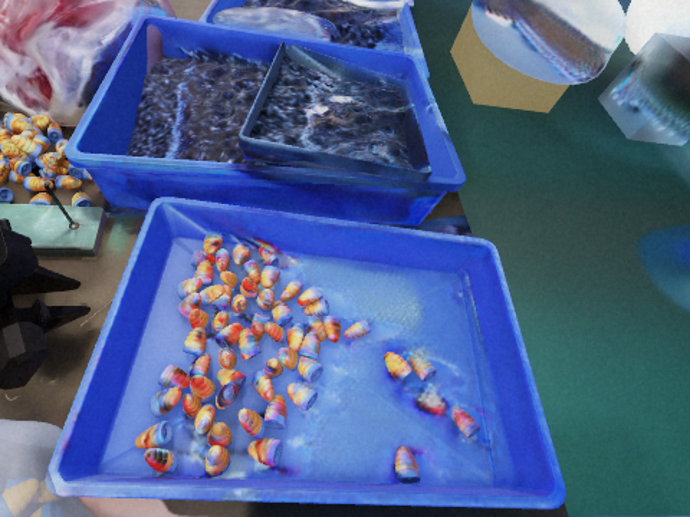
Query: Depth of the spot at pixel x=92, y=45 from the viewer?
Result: 22.4 inches
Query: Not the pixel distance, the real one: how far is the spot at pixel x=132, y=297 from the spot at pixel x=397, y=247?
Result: 14.6 inches
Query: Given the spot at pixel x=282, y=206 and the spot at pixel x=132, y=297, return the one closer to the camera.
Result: The spot at pixel x=132, y=297
